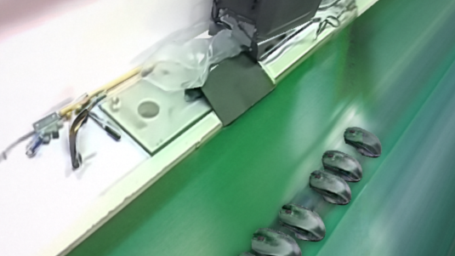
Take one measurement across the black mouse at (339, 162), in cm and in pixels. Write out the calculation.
Physical span ≈ 11.6 cm
Endpoints: (324, 154), (362, 176)
Span in the image = √((362 - 324)² + (176 - 154)²) = 44 px
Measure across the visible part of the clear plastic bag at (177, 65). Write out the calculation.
Physical span ≈ 35.6 cm
Endpoints: (139, 74), (248, 49)
Span in the image = √((248 - 139)² + (74 - 49)²) = 112 px
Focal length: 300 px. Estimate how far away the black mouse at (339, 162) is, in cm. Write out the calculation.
Distance from the camera = focal length × physical span / span in the image = 300 × 11.6 / 44 = 79.1 cm
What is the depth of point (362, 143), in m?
0.847
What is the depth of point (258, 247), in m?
0.661
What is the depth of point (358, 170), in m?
0.804
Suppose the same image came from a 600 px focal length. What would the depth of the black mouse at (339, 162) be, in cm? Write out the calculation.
Distance from the camera = focal length × physical span / span in the image = 600 × 11.6 / 44 = 158.2 cm
